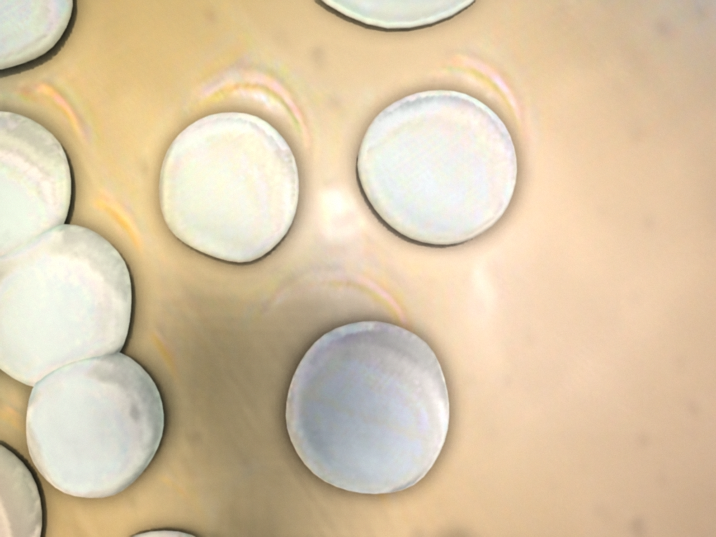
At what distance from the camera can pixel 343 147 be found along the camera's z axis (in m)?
0.134

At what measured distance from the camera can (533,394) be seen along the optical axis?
5.21 inches

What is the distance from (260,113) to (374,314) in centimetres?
4.1

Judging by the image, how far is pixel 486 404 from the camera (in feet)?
0.434

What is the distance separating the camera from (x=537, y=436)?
0.433 ft

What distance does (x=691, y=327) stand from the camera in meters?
0.132

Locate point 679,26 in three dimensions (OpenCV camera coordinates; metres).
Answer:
(0.057, -0.043, 0.135)

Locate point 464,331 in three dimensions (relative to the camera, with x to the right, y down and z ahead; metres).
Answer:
(0.019, 0.011, 0.133)

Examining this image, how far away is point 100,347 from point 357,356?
43mm

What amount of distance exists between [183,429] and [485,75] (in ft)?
0.268

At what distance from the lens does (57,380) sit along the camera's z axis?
0.126 meters

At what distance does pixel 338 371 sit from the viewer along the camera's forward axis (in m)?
0.126

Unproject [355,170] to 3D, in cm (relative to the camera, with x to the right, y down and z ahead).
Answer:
(0.0, -1.7, 13.4)

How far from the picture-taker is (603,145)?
0.134 metres

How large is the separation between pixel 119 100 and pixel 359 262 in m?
0.051

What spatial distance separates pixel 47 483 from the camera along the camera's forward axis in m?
0.133

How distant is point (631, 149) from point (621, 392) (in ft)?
0.140

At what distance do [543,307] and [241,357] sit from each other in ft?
0.176
